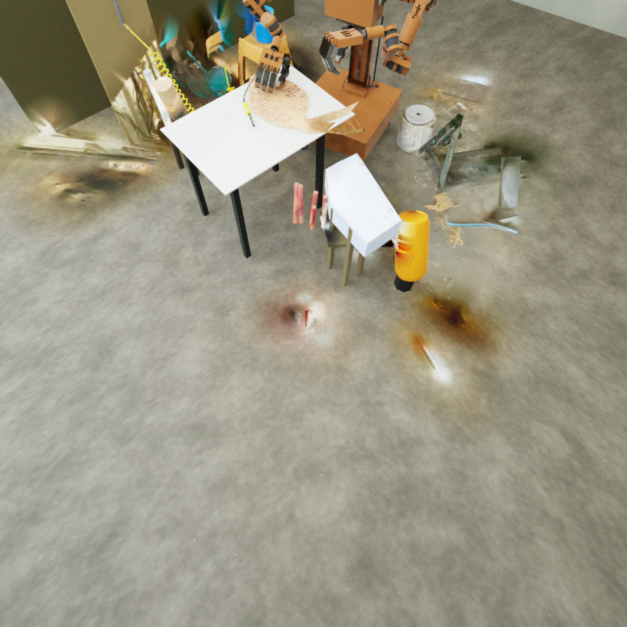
Operator: Need the farther of the brown fish-shaped board at (294, 103) and the white tapered cylinder at (420, 128) from the camera.
Robot: white tapered cylinder
Operator: Now find how far the brown fish-shaped board at (294, 103) is from point (379, 108). In metres, please. Just the number.
Robot: 0.83
Operator: I'm wondering how far the white rectangular block at (370, 199) is from the white tapered cylinder at (420, 128). In metres, please. Just the number.
Robot: 1.15
Operator: In three-dimensional space, how far apart are point (377, 122) and point (354, 205)? In metres, please. Just the number.
Robot: 1.03
Operator: Distance of point (354, 205) from the lens? In metres, please. Just the number.
Robot: 2.28
